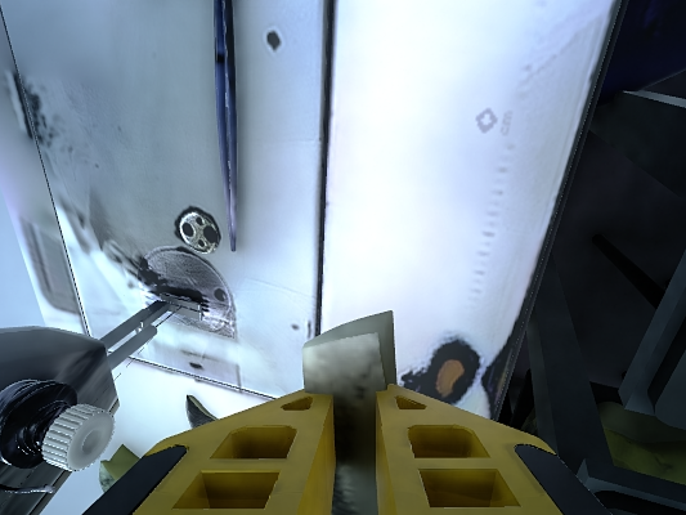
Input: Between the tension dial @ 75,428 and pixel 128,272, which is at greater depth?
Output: Pixel 128,272
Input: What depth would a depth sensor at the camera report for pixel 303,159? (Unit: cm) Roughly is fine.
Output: 21 cm
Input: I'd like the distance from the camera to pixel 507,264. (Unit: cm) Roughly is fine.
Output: 19 cm
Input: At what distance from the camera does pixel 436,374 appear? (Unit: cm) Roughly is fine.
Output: 23 cm
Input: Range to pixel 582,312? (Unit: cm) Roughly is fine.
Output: 94 cm
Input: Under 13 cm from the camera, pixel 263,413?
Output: Yes
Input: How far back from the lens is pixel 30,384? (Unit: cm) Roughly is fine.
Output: 14 cm
